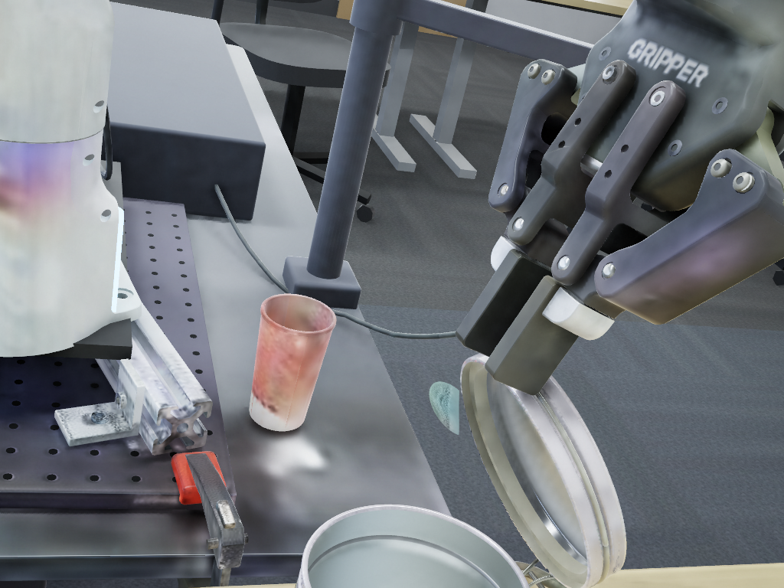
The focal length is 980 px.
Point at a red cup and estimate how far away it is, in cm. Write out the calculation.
Pixel: (289, 357)
Edge pixels: (285, 431), (300, 294)
Apparent span = sqrt((300 - 285)**2 + (431 - 294)**2) = 138 px
True span ~ 10.1 cm
Distance = focal length * true span / apparent span = 980 * 10.1 / 138 = 71.7 cm
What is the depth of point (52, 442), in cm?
63.3
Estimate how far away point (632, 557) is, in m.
1.892
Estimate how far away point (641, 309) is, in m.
0.293
